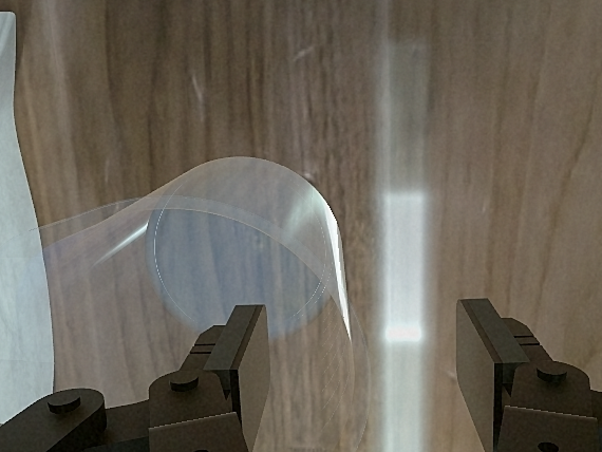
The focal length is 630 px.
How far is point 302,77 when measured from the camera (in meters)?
0.207

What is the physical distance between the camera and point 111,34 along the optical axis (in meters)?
0.207

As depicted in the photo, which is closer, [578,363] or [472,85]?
[472,85]

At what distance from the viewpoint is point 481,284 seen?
0.724 feet

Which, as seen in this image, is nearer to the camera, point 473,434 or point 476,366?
point 476,366

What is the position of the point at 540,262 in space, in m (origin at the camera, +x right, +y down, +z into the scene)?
(0.083, 0.013, 0.217)

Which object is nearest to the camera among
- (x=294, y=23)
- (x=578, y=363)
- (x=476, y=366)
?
(x=476, y=366)

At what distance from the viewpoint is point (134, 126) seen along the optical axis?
0.214 m

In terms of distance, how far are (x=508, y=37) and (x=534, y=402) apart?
0.452ft

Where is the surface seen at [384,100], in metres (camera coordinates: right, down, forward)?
(0.028, -0.041, 0.207)

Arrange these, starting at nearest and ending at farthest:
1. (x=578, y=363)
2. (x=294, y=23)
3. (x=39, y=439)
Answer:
(x=39, y=439)
(x=294, y=23)
(x=578, y=363)

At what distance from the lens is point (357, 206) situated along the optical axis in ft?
0.710

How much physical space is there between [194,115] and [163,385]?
0.394 feet

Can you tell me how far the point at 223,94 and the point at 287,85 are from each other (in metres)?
0.022

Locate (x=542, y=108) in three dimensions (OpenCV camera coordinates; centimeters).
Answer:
(8.0, -3.9, 20.4)

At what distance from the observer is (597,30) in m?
0.197

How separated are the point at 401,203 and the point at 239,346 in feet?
0.342

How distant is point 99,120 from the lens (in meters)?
0.214

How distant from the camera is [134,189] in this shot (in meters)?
0.220

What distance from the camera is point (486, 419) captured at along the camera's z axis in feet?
0.403

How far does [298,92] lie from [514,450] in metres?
0.151

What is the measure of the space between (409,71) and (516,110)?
38 millimetres

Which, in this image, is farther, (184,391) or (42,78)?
(42,78)
